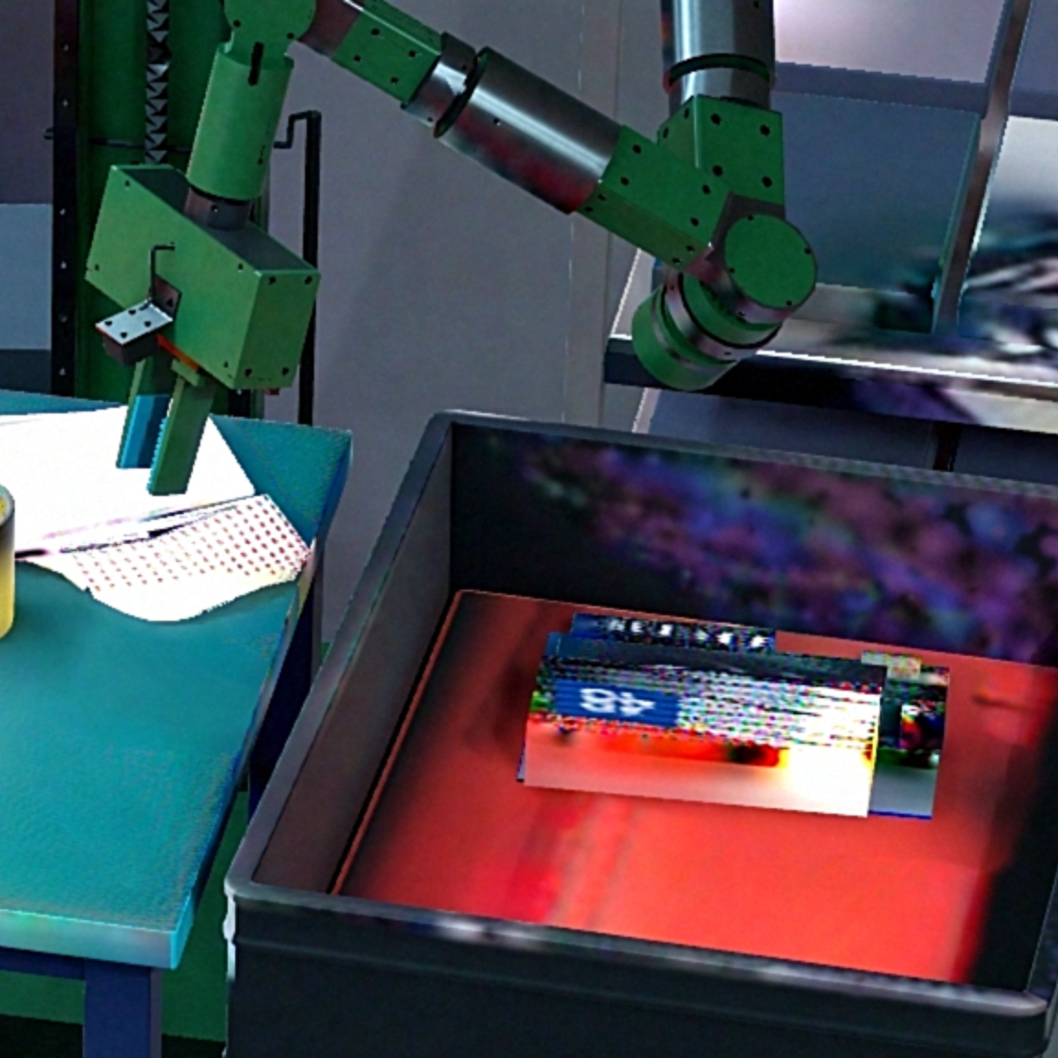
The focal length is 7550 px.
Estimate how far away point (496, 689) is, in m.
4.459
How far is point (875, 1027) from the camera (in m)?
4.026
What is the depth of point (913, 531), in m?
4.497
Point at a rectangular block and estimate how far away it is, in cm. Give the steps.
Pixel: (739, 748)
Edges: (532, 697), (943, 734)
Apparent size = sqrt((943 - 532)^2 + (734 - 697)^2) = 413 px
Real size ≈ 24.4 cm
Distance from the camera = focal length * real size / apparent size = 7550 * 24.4 / 413 = 446.1 cm
